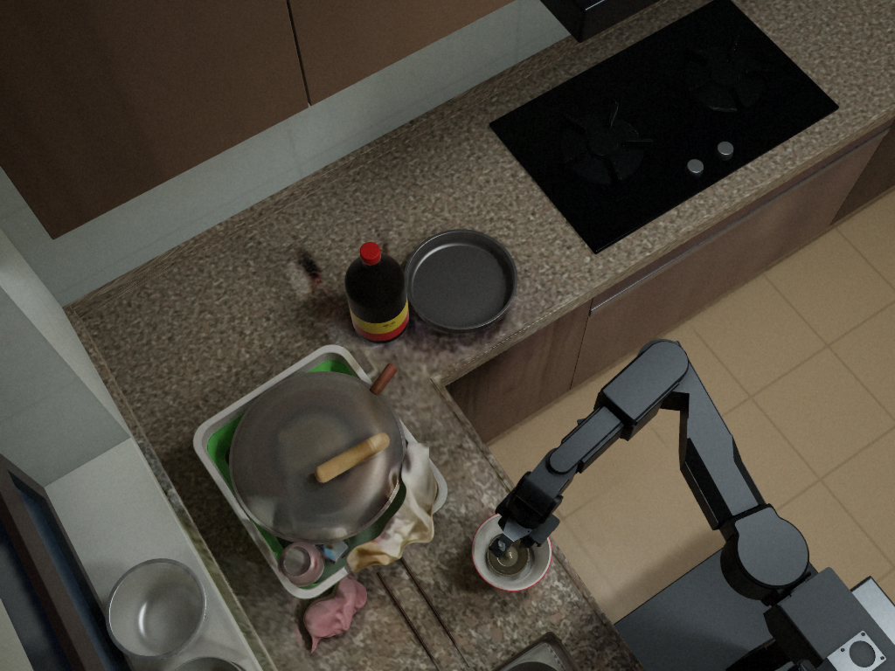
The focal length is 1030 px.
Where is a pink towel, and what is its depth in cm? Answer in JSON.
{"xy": [349, 597], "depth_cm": 196.6}
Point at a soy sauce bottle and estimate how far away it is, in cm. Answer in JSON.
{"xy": [382, 281], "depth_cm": 204.1}
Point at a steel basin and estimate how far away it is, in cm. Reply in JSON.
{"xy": [170, 619], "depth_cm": 189.5}
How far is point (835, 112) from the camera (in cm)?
248.3
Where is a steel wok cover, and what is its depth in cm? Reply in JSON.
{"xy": [338, 454], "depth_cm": 194.8}
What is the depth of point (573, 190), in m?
2.380
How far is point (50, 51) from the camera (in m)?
1.248
